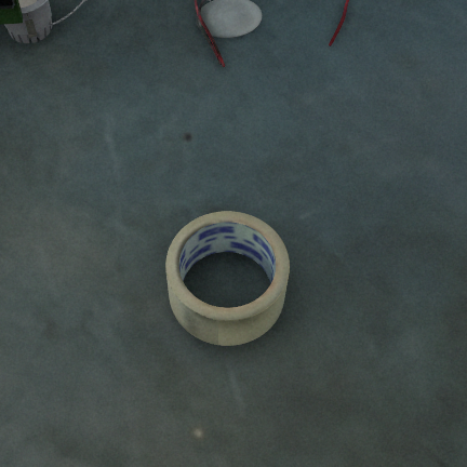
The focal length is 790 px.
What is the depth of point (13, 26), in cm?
81.4
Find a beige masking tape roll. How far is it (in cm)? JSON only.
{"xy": [216, 329], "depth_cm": 62.2}
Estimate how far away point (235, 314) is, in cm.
60.7
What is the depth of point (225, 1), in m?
0.844
